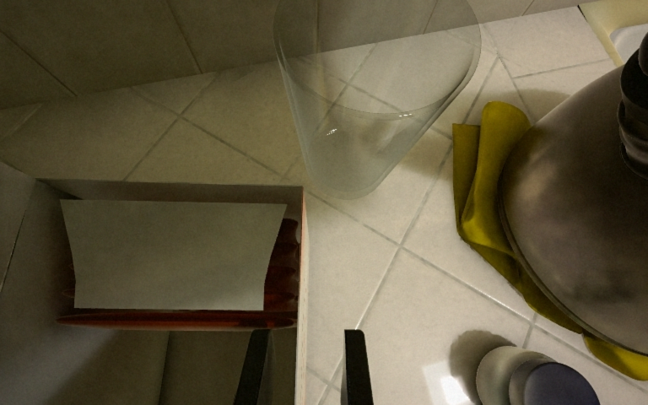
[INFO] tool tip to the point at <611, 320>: 18.8 cm
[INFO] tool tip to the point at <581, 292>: 17.5 cm
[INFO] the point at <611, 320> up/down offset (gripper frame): 4.5 cm down
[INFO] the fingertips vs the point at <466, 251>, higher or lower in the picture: lower
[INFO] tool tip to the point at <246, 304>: 2.7 cm
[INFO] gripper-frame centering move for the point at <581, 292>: 16.1 cm right, 3.3 cm down
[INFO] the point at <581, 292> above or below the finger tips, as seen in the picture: above
